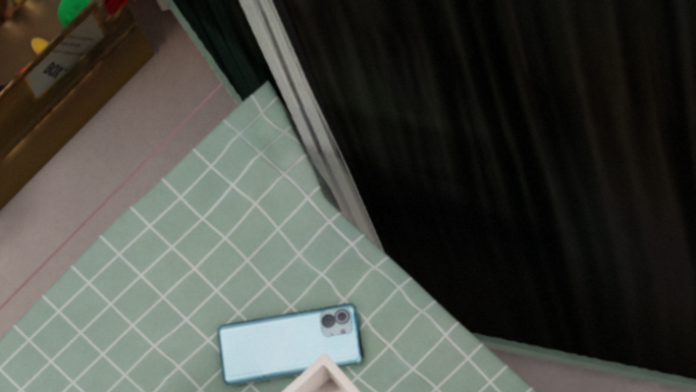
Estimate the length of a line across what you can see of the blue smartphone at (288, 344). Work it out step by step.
True span ≈ 16.4 cm
Opposite edges: (219, 356), (360, 332)
Span in pixels = sqrt((360 - 219)^2 + (356 - 332)^2) = 143 px
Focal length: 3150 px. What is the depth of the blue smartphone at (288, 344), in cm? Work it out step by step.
Distance = focal length * true span / span in pixels = 3150 * 16.4 / 143 = 361.3 cm
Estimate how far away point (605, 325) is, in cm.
407.6
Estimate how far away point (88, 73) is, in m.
4.420
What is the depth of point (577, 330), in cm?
413.8
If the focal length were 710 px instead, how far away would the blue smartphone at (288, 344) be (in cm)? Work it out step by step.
Distance = focal length * true span / span in pixels = 710 * 16.4 / 143 = 81.4 cm
